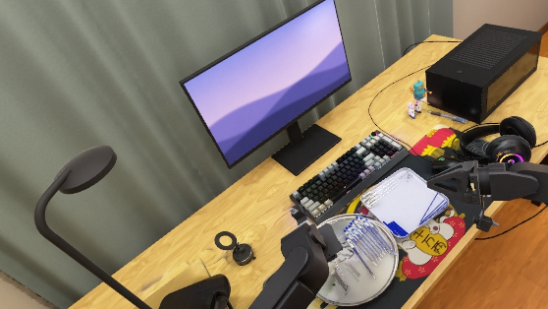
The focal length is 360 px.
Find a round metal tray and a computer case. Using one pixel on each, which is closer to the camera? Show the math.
Round metal tray: at (348, 291), depth ≈ 86.4 cm
Computer case: at (467, 68), depth ≈ 116.7 cm
Comparison: 86.4 < 116.7
Answer: round metal tray
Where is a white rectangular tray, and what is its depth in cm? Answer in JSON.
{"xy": [413, 201], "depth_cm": 100.8}
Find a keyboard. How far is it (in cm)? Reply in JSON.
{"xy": [361, 162], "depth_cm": 113.3}
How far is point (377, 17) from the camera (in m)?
1.515
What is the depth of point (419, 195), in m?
1.018
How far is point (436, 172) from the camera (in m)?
1.067
